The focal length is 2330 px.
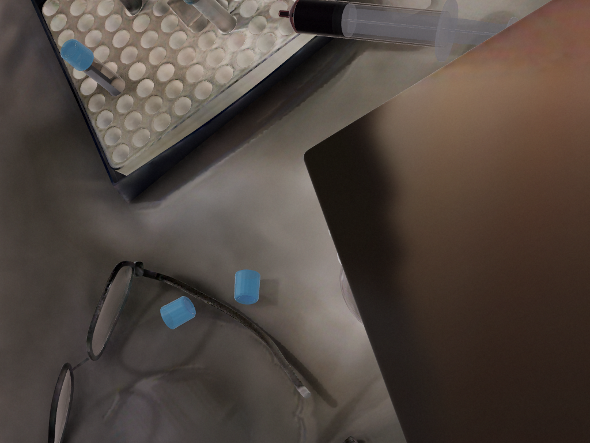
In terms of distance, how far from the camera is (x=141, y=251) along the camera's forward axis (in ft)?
4.64

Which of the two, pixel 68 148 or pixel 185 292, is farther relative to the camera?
pixel 68 148

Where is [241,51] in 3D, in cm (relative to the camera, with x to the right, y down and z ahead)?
(-3.3, -10.3, 140.7)

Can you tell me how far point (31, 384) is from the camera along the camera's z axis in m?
1.42

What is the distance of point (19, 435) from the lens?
140.4cm

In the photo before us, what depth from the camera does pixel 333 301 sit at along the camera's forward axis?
1326 mm

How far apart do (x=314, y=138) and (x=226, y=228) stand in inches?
2.95

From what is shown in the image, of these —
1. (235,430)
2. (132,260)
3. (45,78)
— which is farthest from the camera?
(45,78)

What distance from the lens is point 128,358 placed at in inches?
54.54

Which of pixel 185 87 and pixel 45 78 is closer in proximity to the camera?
pixel 185 87

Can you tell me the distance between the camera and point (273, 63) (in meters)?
1.40

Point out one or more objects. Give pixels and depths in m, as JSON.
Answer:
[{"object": "capped vial", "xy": [222, 22], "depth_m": 1.412}, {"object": "spectacles", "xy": [109, 296], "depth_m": 1.360}, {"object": "syringe", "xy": [309, 22], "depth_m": 1.362}, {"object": "light blue vial cap", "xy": [76, 57], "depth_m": 1.406}, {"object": "clear vial", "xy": [115, 82], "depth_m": 1.438}]

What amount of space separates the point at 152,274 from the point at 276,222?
80 millimetres

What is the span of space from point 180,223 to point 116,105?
0.09m

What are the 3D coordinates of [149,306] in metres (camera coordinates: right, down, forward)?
(-0.087, 0.051, 1.393)

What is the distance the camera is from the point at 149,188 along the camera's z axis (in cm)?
143.0

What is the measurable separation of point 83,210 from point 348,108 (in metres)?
0.19

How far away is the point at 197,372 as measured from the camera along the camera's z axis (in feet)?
4.45
